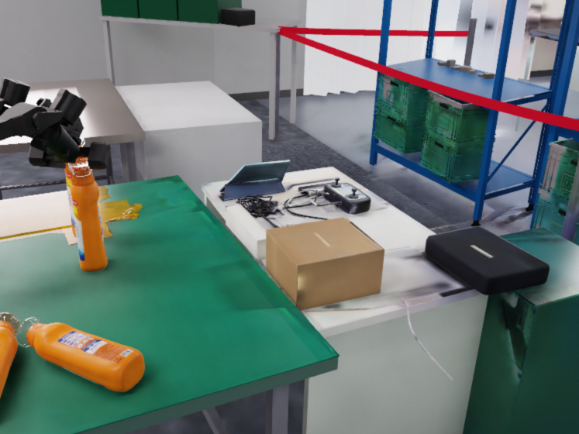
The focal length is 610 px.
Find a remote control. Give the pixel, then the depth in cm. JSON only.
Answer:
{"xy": [351, 195], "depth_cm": 205.6}

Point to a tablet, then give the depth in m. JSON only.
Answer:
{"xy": [256, 174], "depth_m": 2.145}

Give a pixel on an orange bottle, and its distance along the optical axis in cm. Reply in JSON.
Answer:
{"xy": [88, 229], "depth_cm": 156.0}

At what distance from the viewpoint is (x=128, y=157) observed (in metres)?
2.76

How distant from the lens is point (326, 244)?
1.55m

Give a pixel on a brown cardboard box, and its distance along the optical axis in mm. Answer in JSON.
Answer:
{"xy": [313, 278], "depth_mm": 1481}

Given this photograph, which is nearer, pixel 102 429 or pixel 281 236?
pixel 102 429

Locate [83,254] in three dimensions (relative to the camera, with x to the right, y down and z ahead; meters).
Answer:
(-0.534, 0.097, 1.586)

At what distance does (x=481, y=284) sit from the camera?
158.1 centimetres

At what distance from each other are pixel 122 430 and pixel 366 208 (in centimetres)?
115.1

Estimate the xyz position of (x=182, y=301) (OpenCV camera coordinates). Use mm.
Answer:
(-262, 208, 1499)

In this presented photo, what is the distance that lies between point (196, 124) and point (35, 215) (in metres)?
1.18

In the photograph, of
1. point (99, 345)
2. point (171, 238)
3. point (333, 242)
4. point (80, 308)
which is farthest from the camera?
point (171, 238)

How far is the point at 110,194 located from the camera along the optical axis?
2100 mm

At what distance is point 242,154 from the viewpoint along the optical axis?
307.5 cm

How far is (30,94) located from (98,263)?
6.719 ft

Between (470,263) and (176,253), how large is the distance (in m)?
0.81

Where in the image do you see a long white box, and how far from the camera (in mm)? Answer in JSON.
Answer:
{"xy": [256, 246], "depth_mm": 1718}

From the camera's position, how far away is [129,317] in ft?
4.70

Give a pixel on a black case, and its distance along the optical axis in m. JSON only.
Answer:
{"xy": [488, 258], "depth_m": 1.655}

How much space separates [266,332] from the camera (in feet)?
4.56

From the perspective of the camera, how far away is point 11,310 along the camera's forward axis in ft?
4.75

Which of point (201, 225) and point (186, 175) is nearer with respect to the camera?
point (201, 225)
